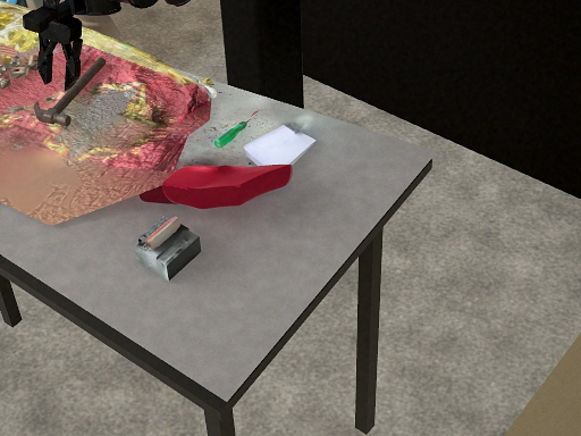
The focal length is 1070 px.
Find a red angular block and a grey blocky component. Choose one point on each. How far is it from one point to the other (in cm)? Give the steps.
Red angular block: at (241, 181), depth: about 224.2 cm
Grey blocky component: at (161, 256), depth: about 214.5 cm
Offset across the image: about 21.9 cm
Depth offset = 224.2 - 214.5 = 9.7 cm
Straight-line distance = sqrt(offset across the image^2 + depth offset^2) = sqrt(21.9^2 + 9.7^2) = 24.0 cm
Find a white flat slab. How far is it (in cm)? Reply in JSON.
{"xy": [291, 141], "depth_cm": 243.4}
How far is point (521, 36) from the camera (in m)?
3.42
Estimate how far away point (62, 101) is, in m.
2.54
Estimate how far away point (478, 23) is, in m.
3.50
